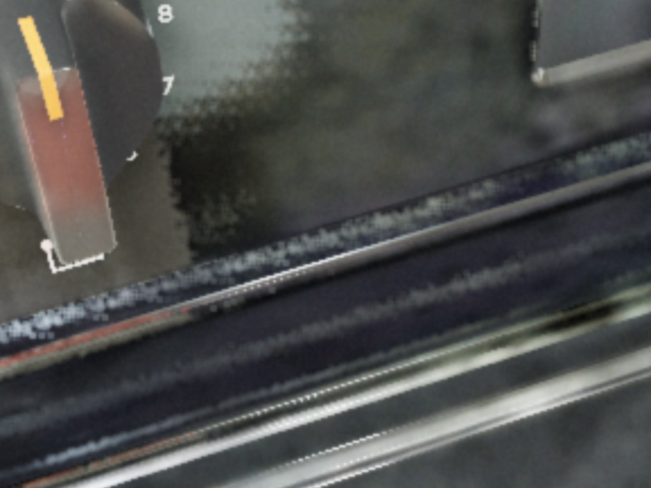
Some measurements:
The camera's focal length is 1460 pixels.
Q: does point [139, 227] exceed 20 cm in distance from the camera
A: Yes.
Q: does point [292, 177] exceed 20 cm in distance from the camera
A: Yes.
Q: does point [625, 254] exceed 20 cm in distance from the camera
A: Yes.
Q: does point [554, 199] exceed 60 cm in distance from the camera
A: No.
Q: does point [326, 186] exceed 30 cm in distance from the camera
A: Yes.
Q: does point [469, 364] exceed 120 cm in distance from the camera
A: No.
